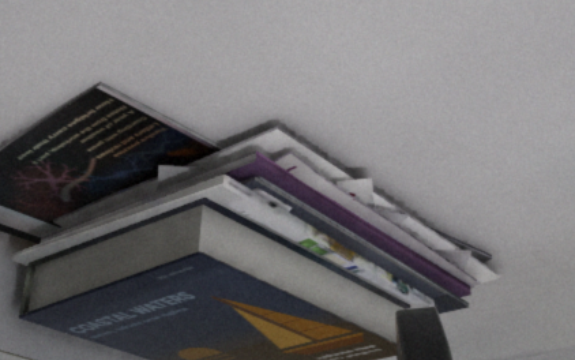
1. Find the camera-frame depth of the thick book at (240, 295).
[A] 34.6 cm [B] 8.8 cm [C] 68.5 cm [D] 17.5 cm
C
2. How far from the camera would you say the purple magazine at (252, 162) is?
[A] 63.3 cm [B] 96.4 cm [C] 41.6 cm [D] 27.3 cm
A
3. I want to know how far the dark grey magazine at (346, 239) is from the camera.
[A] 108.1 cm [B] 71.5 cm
B
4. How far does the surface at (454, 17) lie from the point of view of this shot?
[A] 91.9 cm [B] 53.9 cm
B
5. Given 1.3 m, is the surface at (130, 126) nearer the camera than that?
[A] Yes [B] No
A
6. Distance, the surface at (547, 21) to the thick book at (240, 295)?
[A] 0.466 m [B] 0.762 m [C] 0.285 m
C
